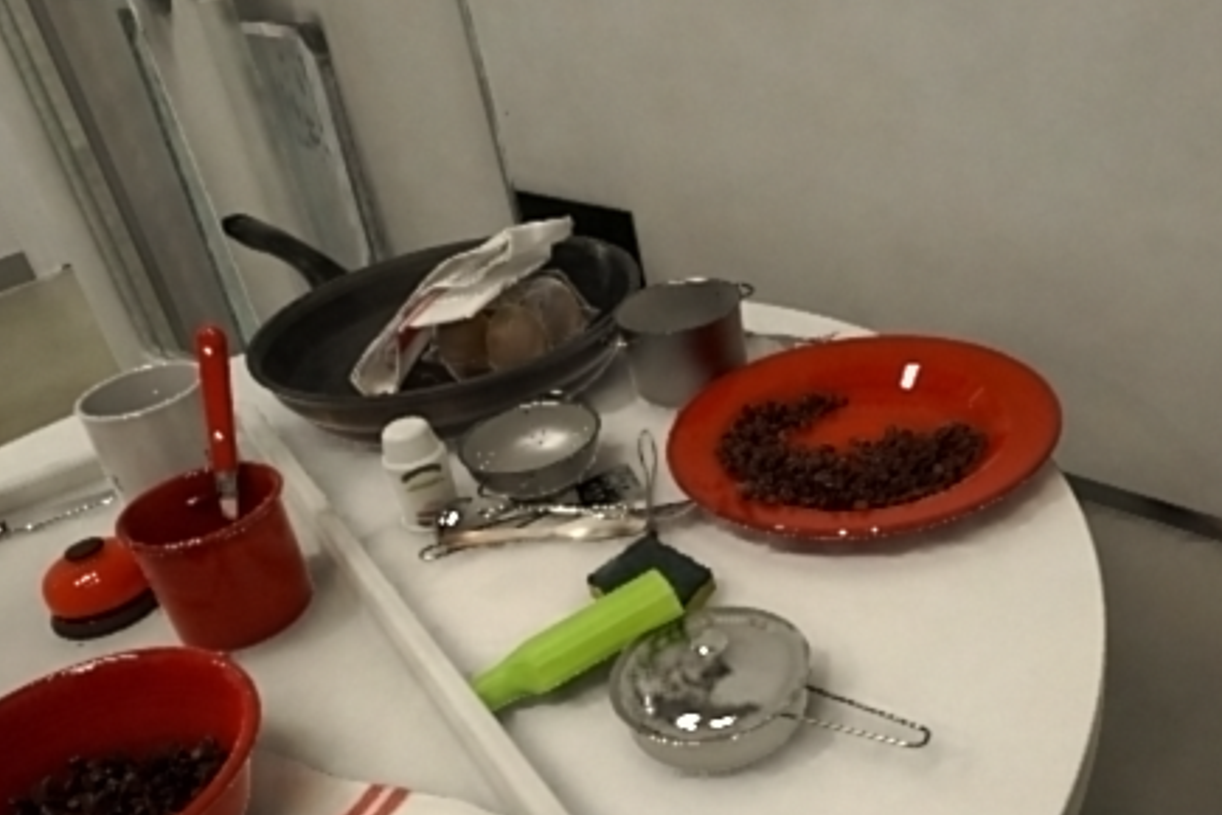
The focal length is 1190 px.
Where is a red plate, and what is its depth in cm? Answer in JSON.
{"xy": [883, 380], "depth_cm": 85.8}
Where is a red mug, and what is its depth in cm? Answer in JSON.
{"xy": [217, 611], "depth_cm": 66.3}
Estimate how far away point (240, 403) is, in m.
0.911
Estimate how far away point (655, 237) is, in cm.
125.7
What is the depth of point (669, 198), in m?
1.212
